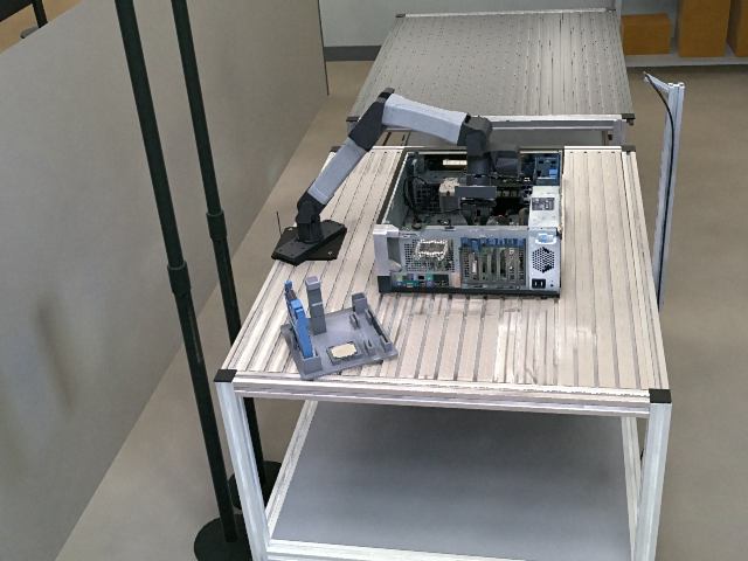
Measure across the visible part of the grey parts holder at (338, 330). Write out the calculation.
Actual size: about 21.2 cm
Edges: (311, 277), (350, 367)
Size in the image = sqrt((350 - 311)^2 + (367 - 277)^2) = 98 px
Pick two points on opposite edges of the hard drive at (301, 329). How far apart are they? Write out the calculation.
Actual size: about 16.7 cm
Edges: (290, 280), (308, 358)
Size in the image = sqrt((308 - 290)^2 + (358 - 280)^2) = 80 px
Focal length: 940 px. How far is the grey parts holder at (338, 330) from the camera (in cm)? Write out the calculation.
Distance = focal length * actual size / size in the image = 940 * 21.2 / 98 = 203.3 cm
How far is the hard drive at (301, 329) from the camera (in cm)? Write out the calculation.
Distance = focal length * actual size / size in the image = 940 * 16.7 / 80 = 196.2 cm
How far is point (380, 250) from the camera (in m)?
2.12
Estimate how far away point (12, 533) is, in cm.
225.1
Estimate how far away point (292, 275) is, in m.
2.31
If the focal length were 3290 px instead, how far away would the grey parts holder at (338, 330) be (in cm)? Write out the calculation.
Distance = focal length * actual size / size in the image = 3290 * 21.2 / 98 = 711.7 cm
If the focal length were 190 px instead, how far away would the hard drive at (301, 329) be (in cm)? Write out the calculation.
Distance = focal length * actual size / size in the image = 190 * 16.7 / 80 = 39.7 cm
